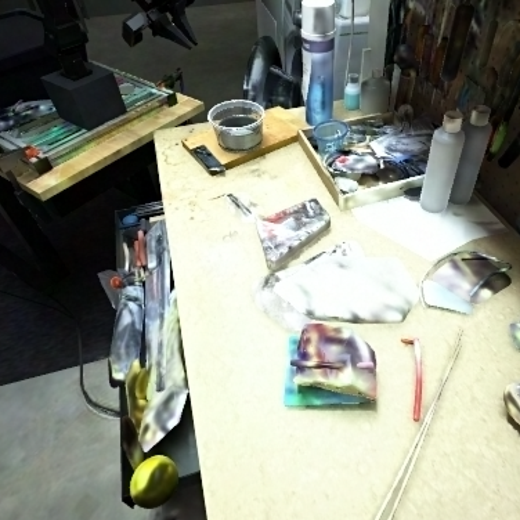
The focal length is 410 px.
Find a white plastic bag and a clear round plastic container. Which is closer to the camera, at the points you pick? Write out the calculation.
White plastic bag: pixel (349, 302), depth ≈ 56.5 cm
Clear round plastic container: pixel (226, 136), depth ≈ 82.7 cm
Depths: 56.5 < 82.7
Closer to the camera: white plastic bag
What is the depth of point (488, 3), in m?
0.680
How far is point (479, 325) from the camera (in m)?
0.594
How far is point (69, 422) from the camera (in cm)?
141.8
